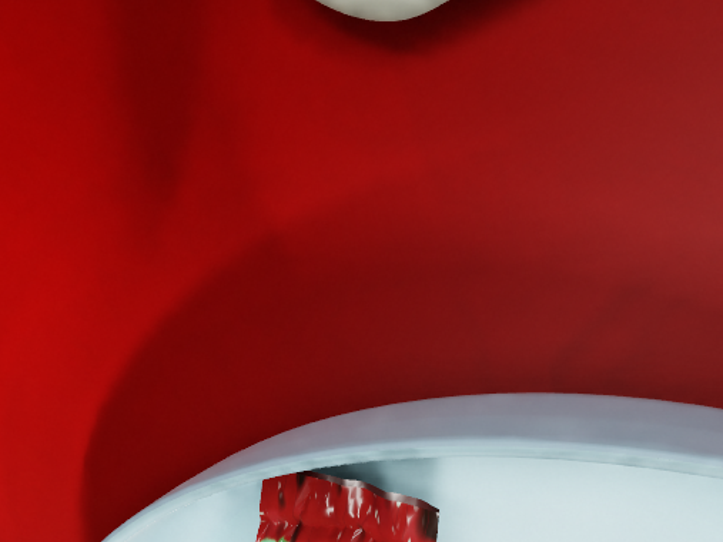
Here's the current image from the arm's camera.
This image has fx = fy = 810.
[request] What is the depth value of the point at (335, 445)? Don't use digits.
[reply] Nine centimetres.
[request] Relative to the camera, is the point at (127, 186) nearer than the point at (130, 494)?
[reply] Yep.
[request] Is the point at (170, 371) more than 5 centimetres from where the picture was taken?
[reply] Yep.
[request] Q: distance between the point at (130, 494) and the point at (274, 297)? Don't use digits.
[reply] Six centimetres.
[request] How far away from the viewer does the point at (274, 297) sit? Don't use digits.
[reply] Eleven centimetres.
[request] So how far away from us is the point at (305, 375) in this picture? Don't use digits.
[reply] Eleven centimetres.
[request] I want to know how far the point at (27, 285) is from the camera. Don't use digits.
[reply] Twelve centimetres.
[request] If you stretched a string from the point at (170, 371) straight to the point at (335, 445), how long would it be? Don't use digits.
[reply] Four centimetres.
